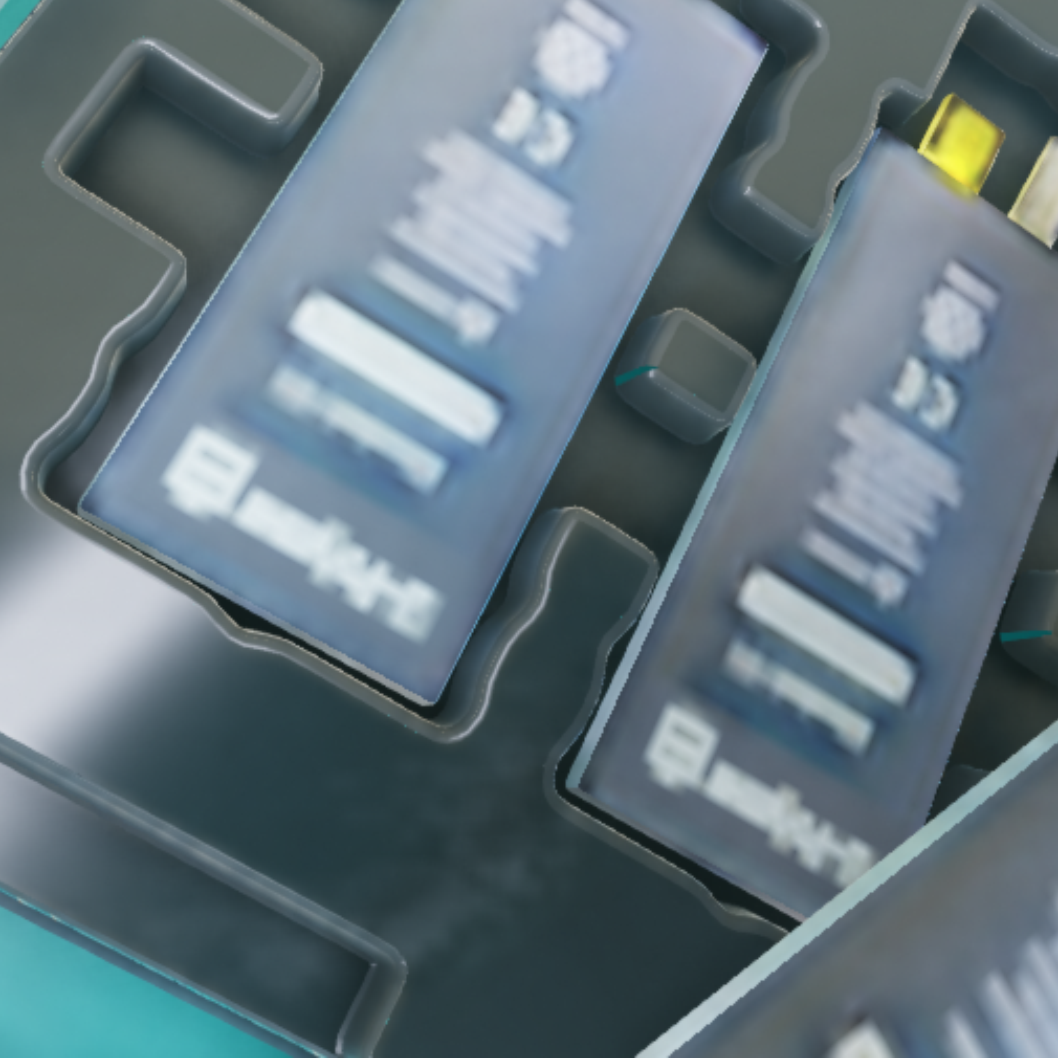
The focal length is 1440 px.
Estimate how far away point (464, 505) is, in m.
0.161
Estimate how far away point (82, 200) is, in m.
0.149
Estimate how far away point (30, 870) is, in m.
0.139
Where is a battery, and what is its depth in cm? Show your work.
Location: (583, 135)
Endpoints: (308, 147), (627, 324)
Size in pixels = √((627 − 308)² + (324 − 147)²) = 365 px
Real size ≈ 4.3 cm
Distance from the camera = focal length × real size ÷ size in pixels = 1440 × 4.3 ÷ 365 = 17.0 cm
